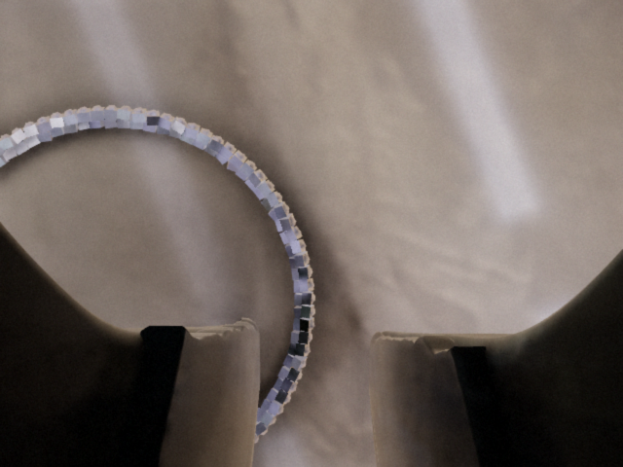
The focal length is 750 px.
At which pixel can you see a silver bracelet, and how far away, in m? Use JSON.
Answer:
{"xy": [136, 122], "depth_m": 0.121}

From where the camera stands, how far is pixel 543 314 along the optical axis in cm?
13.2

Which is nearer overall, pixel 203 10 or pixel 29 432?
pixel 29 432

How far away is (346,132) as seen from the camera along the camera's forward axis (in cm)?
12.9

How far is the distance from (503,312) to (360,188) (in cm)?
3.3

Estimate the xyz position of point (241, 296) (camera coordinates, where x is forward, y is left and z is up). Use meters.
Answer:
(0.131, 0.012, -0.011)

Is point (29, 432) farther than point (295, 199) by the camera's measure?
No

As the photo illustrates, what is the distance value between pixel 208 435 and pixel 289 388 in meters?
0.06

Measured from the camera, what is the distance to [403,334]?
0.09m

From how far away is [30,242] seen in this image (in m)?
0.13

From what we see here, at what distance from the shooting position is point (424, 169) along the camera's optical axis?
129 mm

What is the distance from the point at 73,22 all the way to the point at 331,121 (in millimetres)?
46

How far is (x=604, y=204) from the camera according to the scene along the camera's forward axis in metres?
0.13

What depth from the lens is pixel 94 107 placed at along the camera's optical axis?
0.12m

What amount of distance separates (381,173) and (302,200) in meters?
0.01

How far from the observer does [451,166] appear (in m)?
0.13

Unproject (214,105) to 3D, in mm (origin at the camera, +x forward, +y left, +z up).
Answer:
(128, 16, 22)
